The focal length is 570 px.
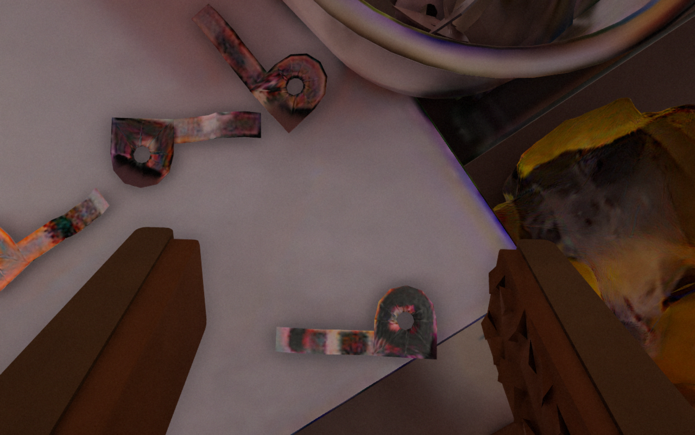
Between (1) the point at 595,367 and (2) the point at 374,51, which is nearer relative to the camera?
(1) the point at 595,367

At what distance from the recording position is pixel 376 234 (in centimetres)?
9.6

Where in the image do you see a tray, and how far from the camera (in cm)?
(377, 60), 7.4 cm

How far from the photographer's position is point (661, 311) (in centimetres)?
69.7

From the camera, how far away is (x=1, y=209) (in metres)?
0.10

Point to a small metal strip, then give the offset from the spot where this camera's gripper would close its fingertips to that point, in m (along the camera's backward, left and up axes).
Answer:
(280,98), offset (-0.030, 0.011, 0.029)

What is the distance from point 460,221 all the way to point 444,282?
1.1 centimetres

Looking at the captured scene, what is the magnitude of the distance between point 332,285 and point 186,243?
1.44 inches

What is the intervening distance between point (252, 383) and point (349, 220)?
1.23 inches

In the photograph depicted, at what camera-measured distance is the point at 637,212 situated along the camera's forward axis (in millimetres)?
721

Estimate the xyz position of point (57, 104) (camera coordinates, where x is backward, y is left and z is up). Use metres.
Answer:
(-0.099, 0.051, 0.020)

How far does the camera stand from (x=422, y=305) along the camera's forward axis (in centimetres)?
9.2

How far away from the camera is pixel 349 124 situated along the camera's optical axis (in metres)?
0.10

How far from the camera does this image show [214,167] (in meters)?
0.10

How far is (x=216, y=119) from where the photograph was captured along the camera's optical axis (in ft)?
0.30

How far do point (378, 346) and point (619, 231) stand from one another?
68.9 centimetres

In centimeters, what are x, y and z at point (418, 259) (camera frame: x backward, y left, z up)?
(-9.5, -1.2, -0.7)

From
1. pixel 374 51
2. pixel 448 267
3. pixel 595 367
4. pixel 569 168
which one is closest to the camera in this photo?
pixel 595 367

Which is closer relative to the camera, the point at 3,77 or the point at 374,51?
the point at 374,51
